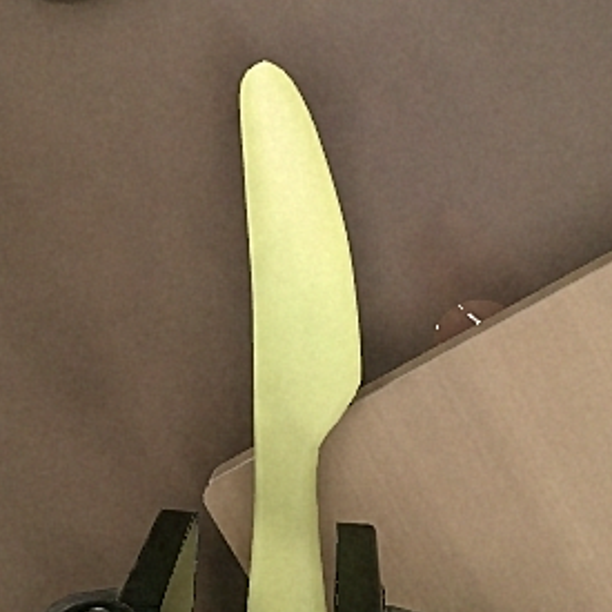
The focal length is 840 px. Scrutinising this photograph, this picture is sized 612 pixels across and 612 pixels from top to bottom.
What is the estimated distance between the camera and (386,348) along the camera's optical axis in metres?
0.190

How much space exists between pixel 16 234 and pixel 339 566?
0.106 meters

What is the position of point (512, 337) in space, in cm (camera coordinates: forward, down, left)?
(17.5, 0.7, -4.3)

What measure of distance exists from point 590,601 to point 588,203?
86 millimetres

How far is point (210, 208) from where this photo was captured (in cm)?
18.8

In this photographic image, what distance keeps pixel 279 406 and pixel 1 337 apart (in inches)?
2.72

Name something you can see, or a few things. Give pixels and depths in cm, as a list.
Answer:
- yellow-green knife (301, 350): 17.3 cm

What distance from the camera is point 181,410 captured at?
0.194 m

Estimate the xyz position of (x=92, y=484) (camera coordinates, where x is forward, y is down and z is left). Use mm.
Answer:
(197, 42, 50)

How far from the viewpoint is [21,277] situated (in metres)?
0.192

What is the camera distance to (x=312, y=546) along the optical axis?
177mm

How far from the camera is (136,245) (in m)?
0.190

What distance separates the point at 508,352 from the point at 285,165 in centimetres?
6.0

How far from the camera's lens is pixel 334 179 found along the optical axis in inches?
7.34

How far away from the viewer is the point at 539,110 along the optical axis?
0.183 metres
